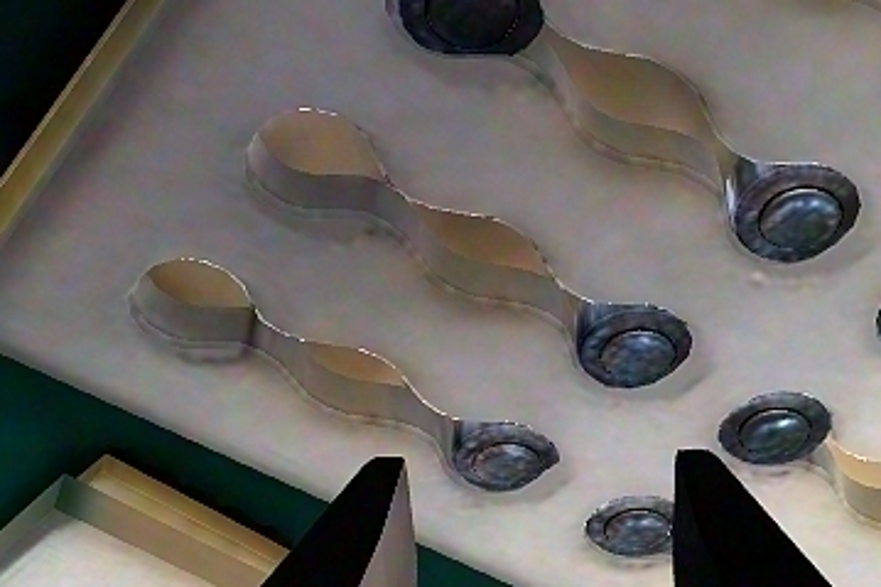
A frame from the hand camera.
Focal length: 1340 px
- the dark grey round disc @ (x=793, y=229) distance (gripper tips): 4 centimetres.
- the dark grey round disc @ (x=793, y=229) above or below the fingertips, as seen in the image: Above.
